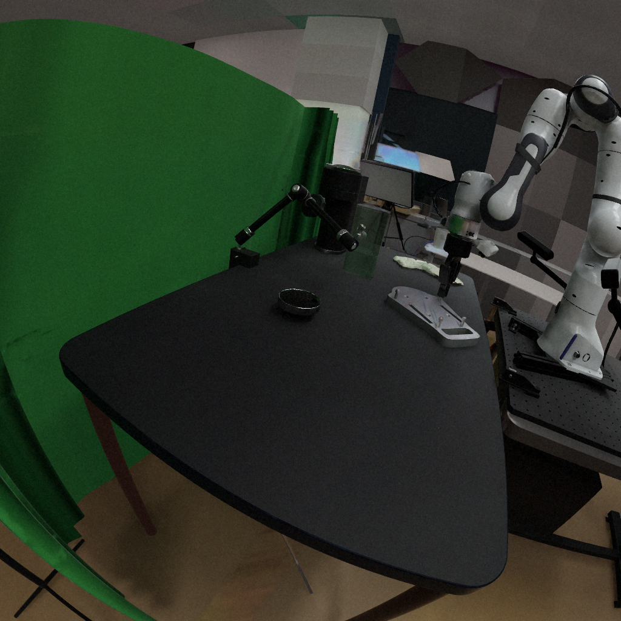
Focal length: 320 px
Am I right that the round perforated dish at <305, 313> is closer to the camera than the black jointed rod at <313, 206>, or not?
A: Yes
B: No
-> A
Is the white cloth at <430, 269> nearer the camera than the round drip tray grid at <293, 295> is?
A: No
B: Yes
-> A
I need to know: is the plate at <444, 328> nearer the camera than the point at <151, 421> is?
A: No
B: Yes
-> A
